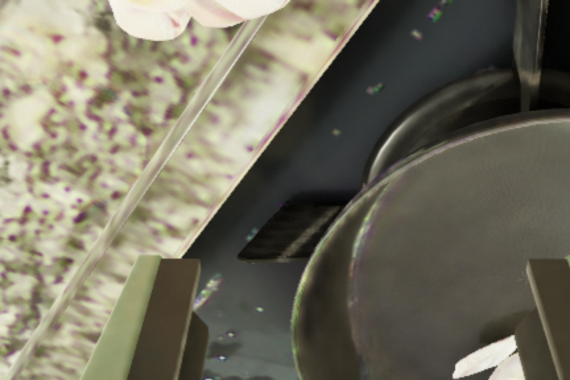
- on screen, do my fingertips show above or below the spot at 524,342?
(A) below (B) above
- (B)
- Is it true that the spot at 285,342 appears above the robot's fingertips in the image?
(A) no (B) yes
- (A)
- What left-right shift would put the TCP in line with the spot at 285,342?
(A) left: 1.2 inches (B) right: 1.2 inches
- (A)
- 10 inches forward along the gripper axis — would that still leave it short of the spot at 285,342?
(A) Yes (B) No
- (B)
